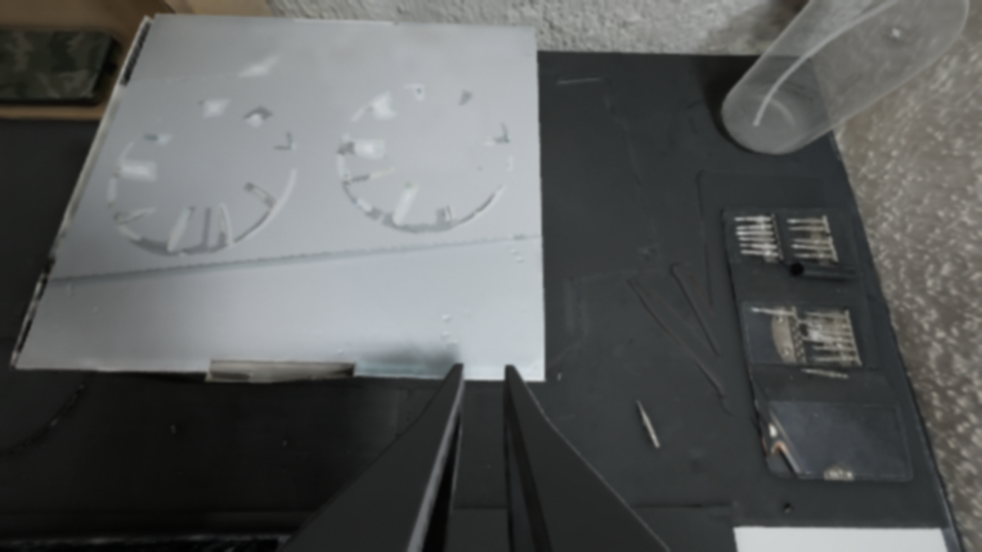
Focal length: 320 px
For the fingers to line up with the black screwdriver bit case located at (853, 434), the hand should shift 25.6 cm right.
Laterally, the box located at (396, 147) lies away from the gripper tips by 4.8 cm left.
Centering the tool tip on point (846, 304) calls for a sideways translation of 27.8 cm right.
